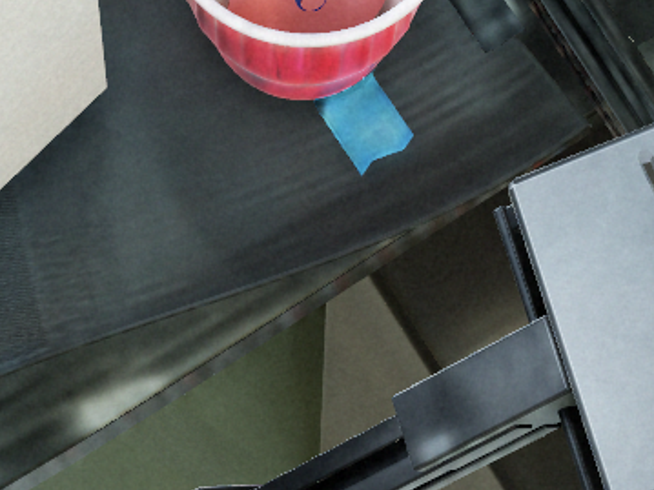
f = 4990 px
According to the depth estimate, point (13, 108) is 1.6 m from the camera.
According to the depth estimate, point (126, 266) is 1.7 m from the camera.
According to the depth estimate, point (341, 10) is 1.7 m from the camera.
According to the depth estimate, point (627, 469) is 1.3 m from the camera.
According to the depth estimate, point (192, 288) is 1.7 m from the camera.
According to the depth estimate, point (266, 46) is 1.6 m from the camera.
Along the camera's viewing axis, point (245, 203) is 1.7 m out.
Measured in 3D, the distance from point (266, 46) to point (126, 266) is 0.1 m.
